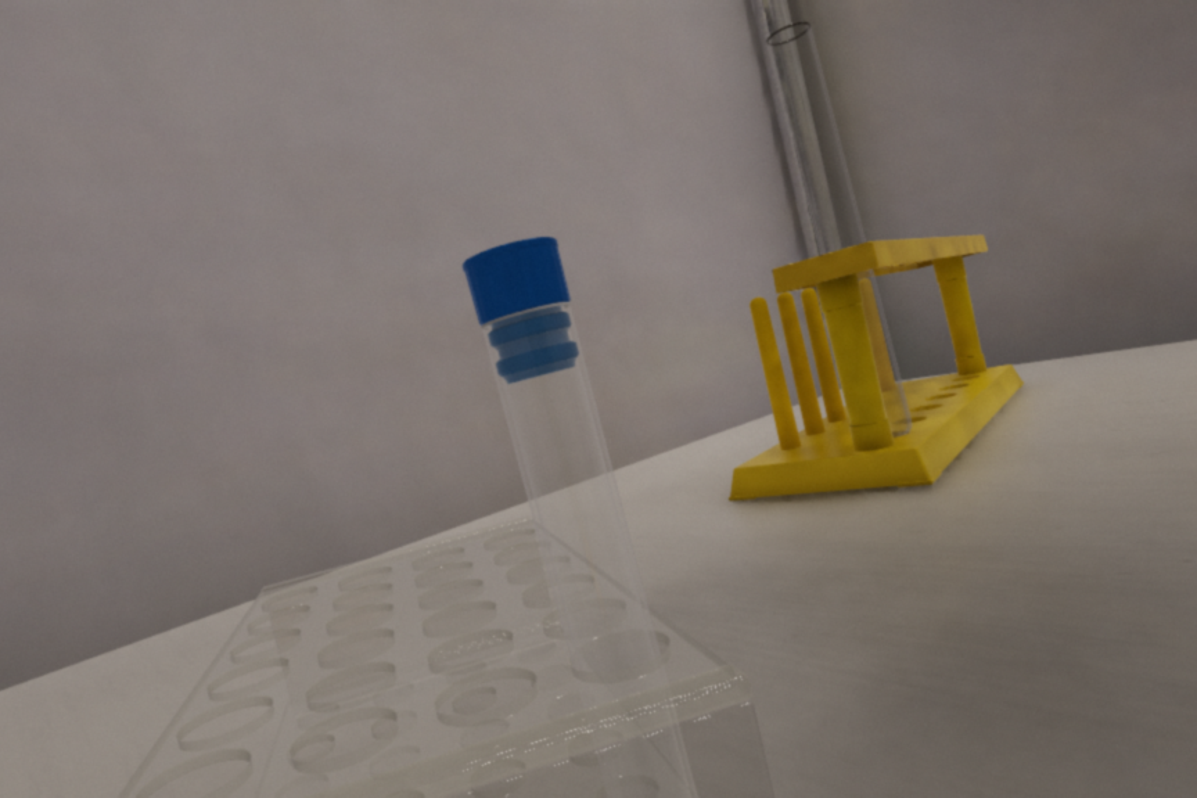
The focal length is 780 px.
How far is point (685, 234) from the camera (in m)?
0.65
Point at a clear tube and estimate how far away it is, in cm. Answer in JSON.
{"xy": [833, 232], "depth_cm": 31.9}
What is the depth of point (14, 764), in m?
0.22
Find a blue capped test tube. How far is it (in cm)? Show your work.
Pixel: (597, 556)
Endpoints: (528, 501), (615, 479)
Apparent span = √((615 - 528)² + (501 - 479)²) = 90 px
True span ≈ 1.1 cm
Depth = focal length × true span / apparent span = 780 × 1.1 / 90 = 9.5 cm
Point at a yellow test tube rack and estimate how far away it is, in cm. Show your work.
Pixel: (844, 464)
Endpoints: (860, 244), (880, 487)
Apparent span = √((880 - 860)² + (487 - 244)²) = 244 px
True span ≈ 9.2 cm
Depth = focal length × true span / apparent span = 780 × 9.2 / 244 = 29.4 cm
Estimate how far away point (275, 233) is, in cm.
44.6
